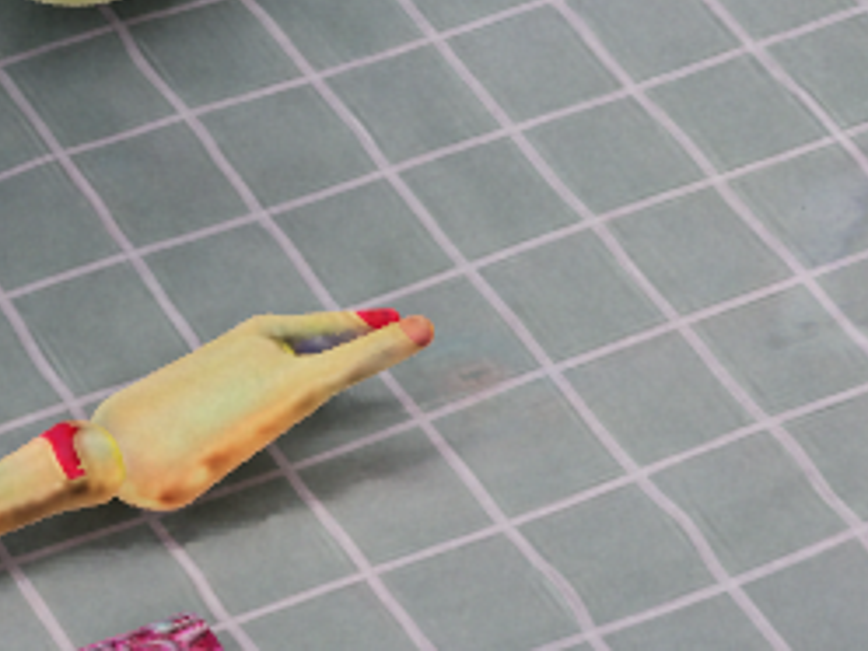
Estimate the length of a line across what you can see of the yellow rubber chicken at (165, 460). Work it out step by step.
Physical span: about 3.4 cm
Endpoints: (126, 389), (189, 503)
Span in the image = sqrt((189 - 126)^2 + (503 - 389)^2) = 130 px
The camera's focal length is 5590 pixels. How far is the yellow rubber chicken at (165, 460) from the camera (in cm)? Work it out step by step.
Depth = focal length * physical span / span in the image = 5590 * 3.4 / 130 = 146.2 cm
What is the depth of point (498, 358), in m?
1.46
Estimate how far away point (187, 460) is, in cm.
139.5
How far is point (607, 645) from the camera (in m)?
1.37
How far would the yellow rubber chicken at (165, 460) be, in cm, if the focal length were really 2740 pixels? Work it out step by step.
Depth = focal length * physical span / span in the image = 2740 * 3.4 / 130 = 71.7 cm
